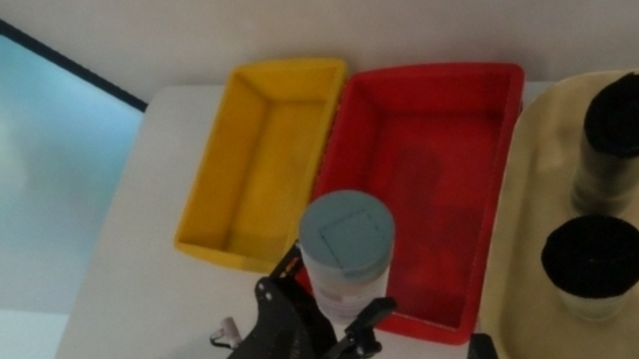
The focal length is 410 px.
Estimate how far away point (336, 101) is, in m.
0.436
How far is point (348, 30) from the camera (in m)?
0.429
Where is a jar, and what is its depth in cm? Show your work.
Pixel: (343, 311)
Opposite edges: (316, 299), (384, 294)
Apparent span = sqrt((384 - 316)^2 + (299 - 294)^2) = 68 px
True span ≈ 4.1 cm
Distance = focal length * true span / apparent span = 410 * 4.1 / 68 = 24.7 cm
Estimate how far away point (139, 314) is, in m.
0.601
